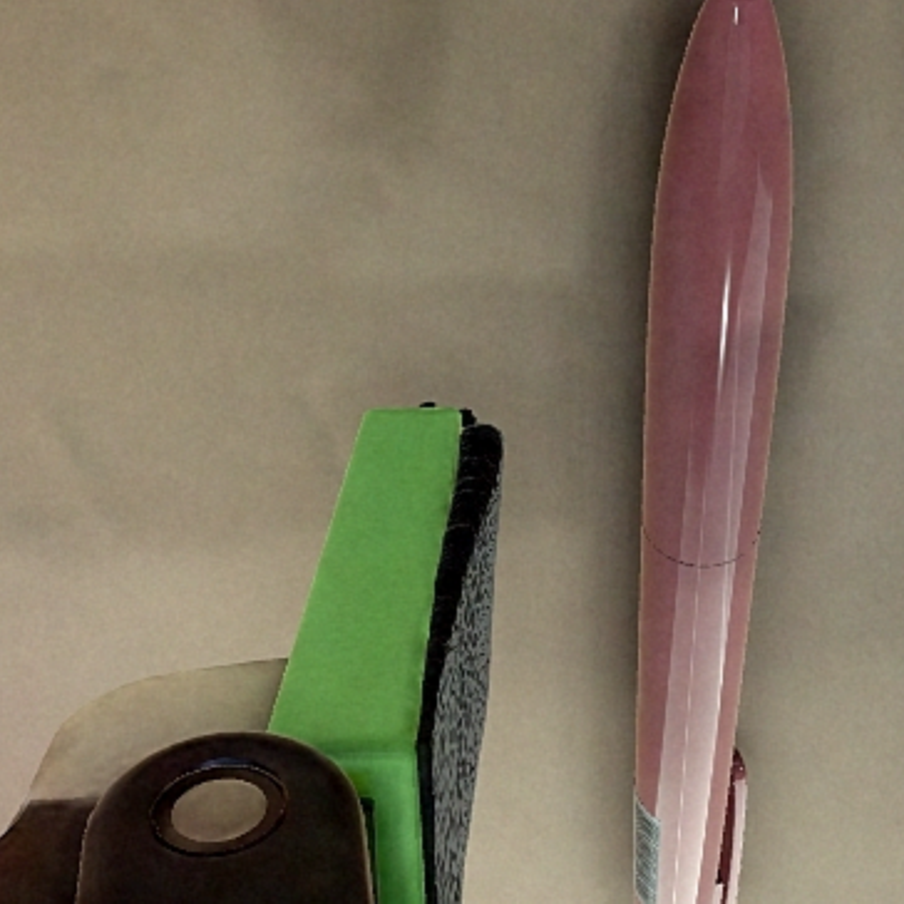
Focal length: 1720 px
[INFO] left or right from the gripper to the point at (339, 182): left
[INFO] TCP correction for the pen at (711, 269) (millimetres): left by 1, then up by 18
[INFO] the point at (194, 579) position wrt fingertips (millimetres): left by 48, then down by 26, then forward by 35
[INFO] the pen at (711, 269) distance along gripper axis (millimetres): 5
